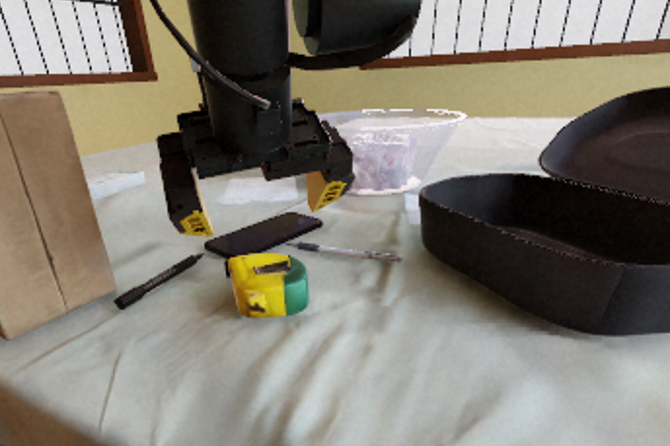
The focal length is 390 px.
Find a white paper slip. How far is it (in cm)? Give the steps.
Position in the image: (240, 193)
Endpoints: (224, 192), (295, 188)
Span in pixels = √((295 - 224)² + (192 - 188)²) = 71 px
Actual span ≈ 14.6 cm
Depth = focal length × actual span / span in pixels = 390 × 14.6 / 71 = 80.2 cm
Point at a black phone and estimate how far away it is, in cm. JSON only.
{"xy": [263, 240], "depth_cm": 52.4}
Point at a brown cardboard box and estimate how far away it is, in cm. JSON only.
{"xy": [6, 182], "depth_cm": 32.7}
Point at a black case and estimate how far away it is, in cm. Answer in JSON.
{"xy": [637, 252], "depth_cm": 42.4}
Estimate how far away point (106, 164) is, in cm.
114.1
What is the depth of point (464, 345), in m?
0.324
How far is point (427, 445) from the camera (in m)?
0.239
